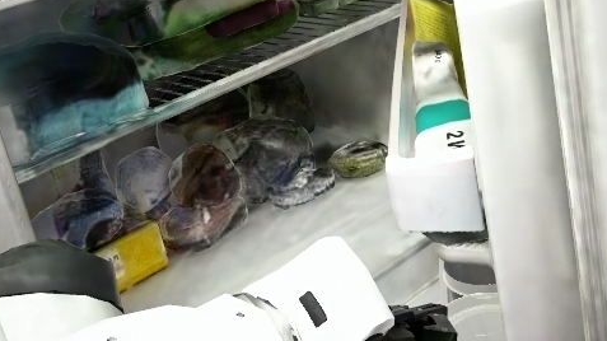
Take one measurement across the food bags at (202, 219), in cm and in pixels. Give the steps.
Real size ≈ 6.5 cm
Edges: (200, 203), (208, 247)
Size in the image = √((208 − 200)² + (247 − 203)²) = 45 px
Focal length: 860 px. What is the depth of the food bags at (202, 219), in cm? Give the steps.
Depth = focal length × real size / size in the image = 860 × 6.5 / 45 = 124.2 cm
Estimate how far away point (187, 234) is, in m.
1.230
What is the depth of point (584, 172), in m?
0.484
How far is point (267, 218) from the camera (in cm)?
130.8
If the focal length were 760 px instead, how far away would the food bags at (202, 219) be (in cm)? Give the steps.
Depth = focal length × real size / size in the image = 760 × 6.5 / 45 = 109.8 cm
